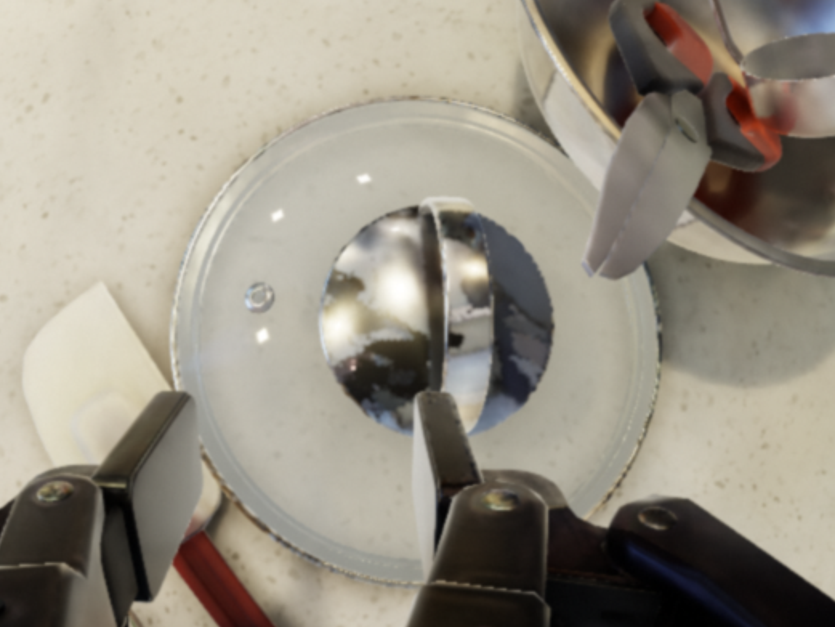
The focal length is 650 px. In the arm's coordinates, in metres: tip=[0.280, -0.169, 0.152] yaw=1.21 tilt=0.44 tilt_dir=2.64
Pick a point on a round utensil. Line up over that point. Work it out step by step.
Round utensil: at (795, 95)
Where the gripper would land: (309, 437)
Gap right in the picture ≈ 0.178 m
Gap up in the picture ≈ 0.121 m
Picture right, in the arm's axes = (cos(yaw), sin(yaw)) = (cos(1.21), sin(1.21)) = (0.353, 0.936)
Picture up, in the arm's axes = (-sin(yaw), cos(yaw)) = (-0.936, 0.353)
Move = gap right * picture right + gap up * picture up = 0.178 * (0.353, 0.936) + 0.121 * (-0.936, 0.353) = (-0.050, 0.209) m
New position = tip + move = (0.280, -0.169) + (-0.050, 0.209) = (0.230, 0.040) m
Length of the move = sqrt((-0.050)^2 + 0.209^2) = 0.215 m
Lined up before the move (within 0.02 m)? 0.215 >= 0.02, so no
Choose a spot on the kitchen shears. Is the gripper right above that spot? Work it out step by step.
Kitchen shears: at (638, 209)
Where the gripper would land: (309, 437)
Gap right in the picture ≈ 0.072 m
Gap up in the picture ≈ 0.049 m
Picture right, in the arm's axes = (cos(yaw), sin(yaw)) = (cos(1.21), sin(1.21)) = (0.353, 0.936)
Picture up, in the arm's axes = (-sin(yaw), cos(yaw)) = (-0.936, 0.353)
Move = gap right * picture right + gap up * picture up = 0.072 * (0.353, 0.936) + 0.049 * (-0.936, 0.353) = (-0.020, 0.085) m
New position = tip + move = (0.280, -0.169) + (-0.020, 0.085) = (0.260, -0.084) m
Length of the move = sqrt((-0.020)^2 + 0.085^2) = 0.087 m
Lined up (within 0.02 m)? 0.087 >= 0.02, so no
